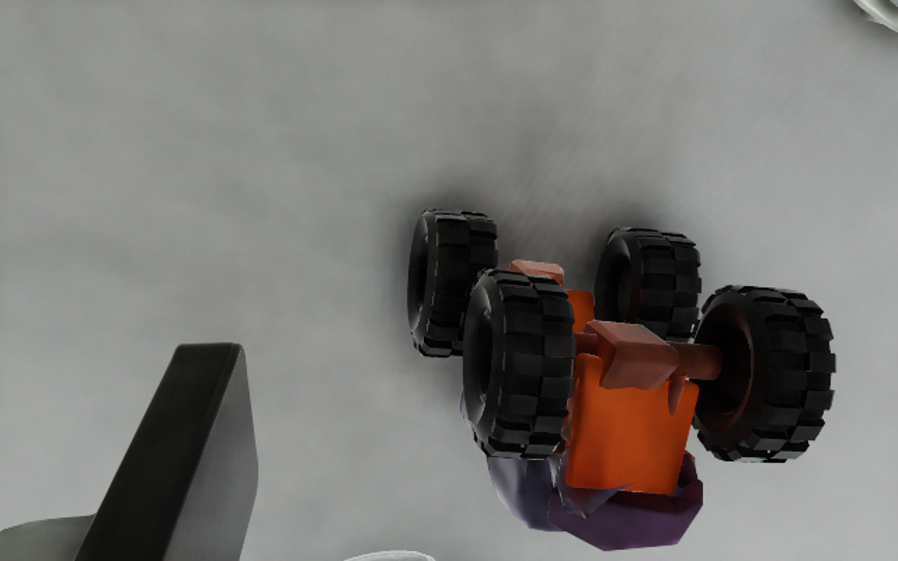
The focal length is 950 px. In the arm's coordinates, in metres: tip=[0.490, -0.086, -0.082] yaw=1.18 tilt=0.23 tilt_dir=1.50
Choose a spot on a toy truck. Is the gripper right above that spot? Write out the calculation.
Toy truck: at (585, 422)
Where the gripper would land: (564, 339)
Error right in the image: about 0.006 m
Error up in the image: about -0.018 m
Image right, in the arm's axes = (cos(yaw), sin(yaw)) = (cos(1.18), sin(1.18)) = (0.381, 0.925)
Image up, in the arm's axes = (-sin(yaw), cos(yaw)) = (-0.925, 0.381)
Move = error right * image right + error up * image up = 0.006 * (0.381, 0.925) + (-0.018) * (-0.925, 0.381) = (0.019, -0.001) m
Goal = tip + move = (0.490, -0.086) + (0.019, -0.001) = (0.509, -0.087) m
Distance to move = sqrt(0.019^2 + (-0.001)^2) = 0.019 m
Lined up (within 0.02 m)? 0.019 < 0.02, so yes
